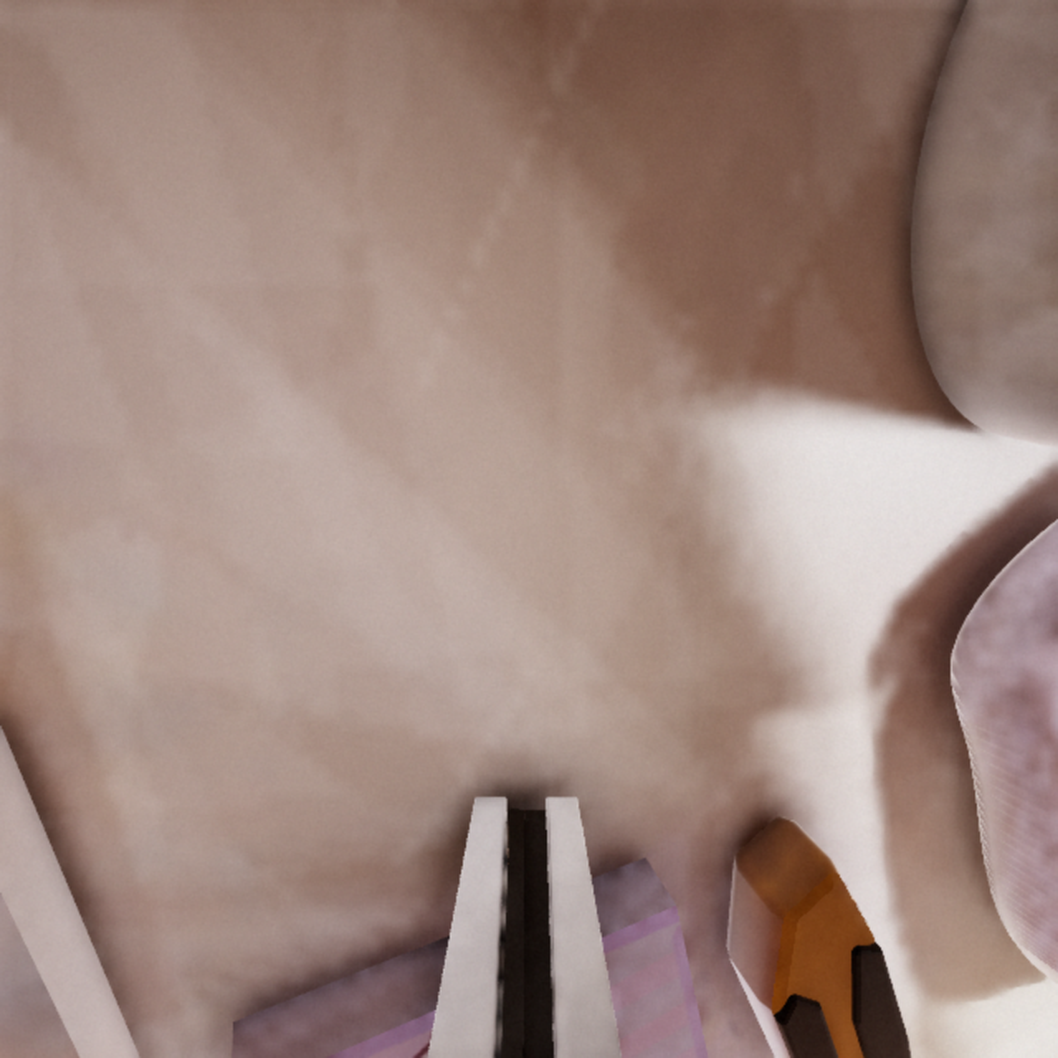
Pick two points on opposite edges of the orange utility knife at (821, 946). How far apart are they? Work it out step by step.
Actual span ≈ 2.5 cm
Endpoints: (742, 983), (869, 925)
Span in pixels = √((869 − 742)² + (983 − 925)²) = 140 px
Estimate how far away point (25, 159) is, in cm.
4.7
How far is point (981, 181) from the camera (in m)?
0.07
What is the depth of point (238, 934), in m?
0.08
